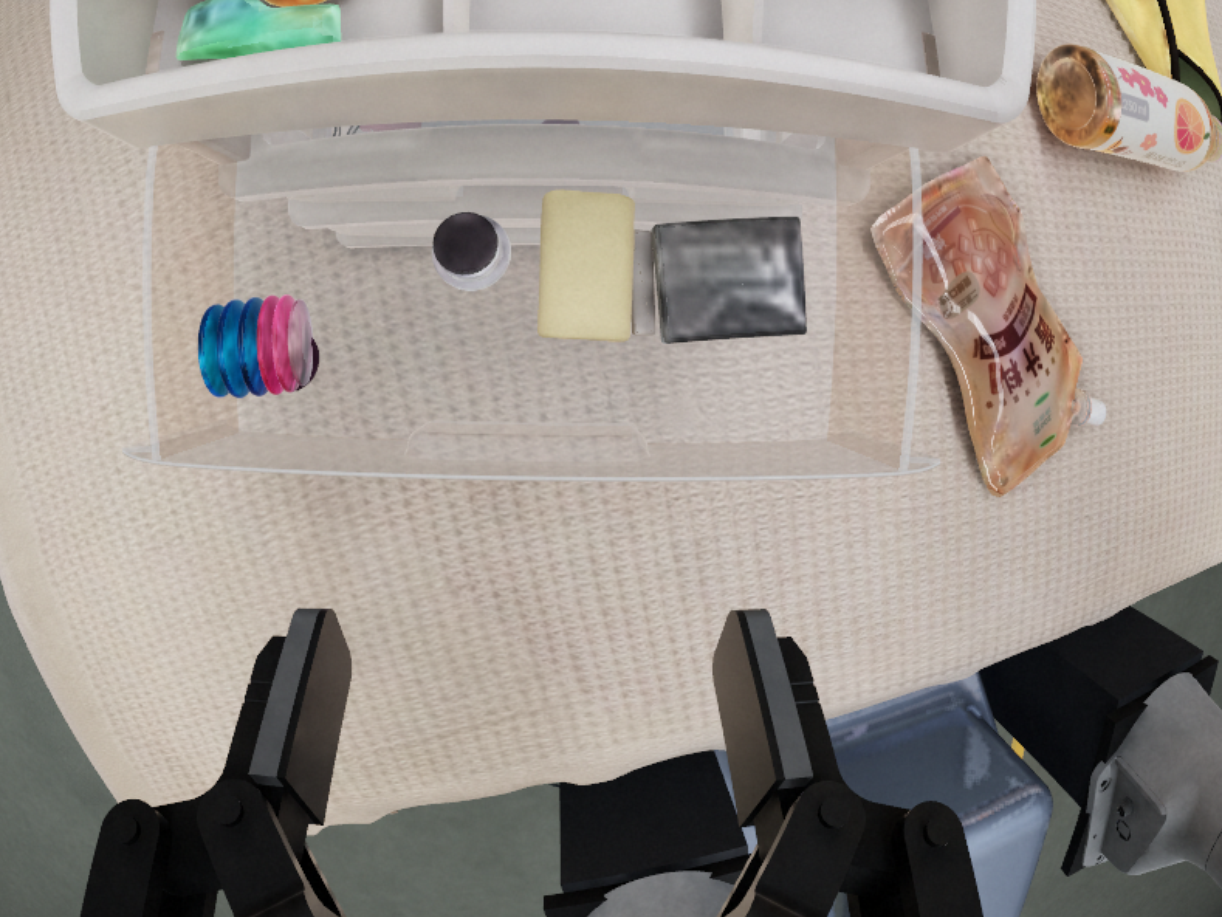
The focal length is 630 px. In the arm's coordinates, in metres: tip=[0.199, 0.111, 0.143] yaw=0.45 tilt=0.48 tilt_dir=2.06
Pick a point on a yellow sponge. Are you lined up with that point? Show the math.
Yellow sponge: pixel (604, 234)
Where the gripper would land: (544, 453)
Error right in the image: about 0.018 m
Error up in the image: about 0.086 m
Image right, in the arm's axes = (cos(yaw), sin(yaw)) = (cos(0.45), sin(0.45)) = (0.900, 0.435)
Image up, in the arm's axes = (-sin(yaw), cos(yaw)) = (-0.435, 0.900)
Move = error right * image right + error up * image up = 0.018 * (0.900, 0.435) + 0.086 * (-0.435, 0.900) = (-0.021, 0.085) m
Goal = tip + move = (0.199, 0.111) + (-0.021, 0.085) = (0.178, 0.196) m
Length of the move = sqrt((-0.021)^2 + 0.085^2) = 0.088 m
Lined up (within 0.02 m)? 0.088 >= 0.02, so no
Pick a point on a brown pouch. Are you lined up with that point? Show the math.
Brown pouch: pixel (987, 357)
Where the gripper would land: (544, 453)
Error right in the image: about 0.246 m
Error up in the image: about 0.066 m
Image right, in the arm's axes = (cos(yaw), sin(yaw)) = (cos(0.45), sin(0.45)) = (0.900, 0.435)
Image up, in the arm's axes = (-sin(yaw), cos(yaw)) = (-0.435, 0.900)
Move = error right * image right + error up * image up = 0.246 * (0.900, 0.435) + 0.066 * (-0.435, 0.900) = (0.193, 0.166) m
Goal = tip + move = (0.199, 0.111) + (0.193, 0.166) = (0.392, 0.277) m
Length of the move = sqrt(0.193^2 + 0.166^2) = 0.255 m
Lined up (within 0.02 m)? 0.255 >= 0.02, so no
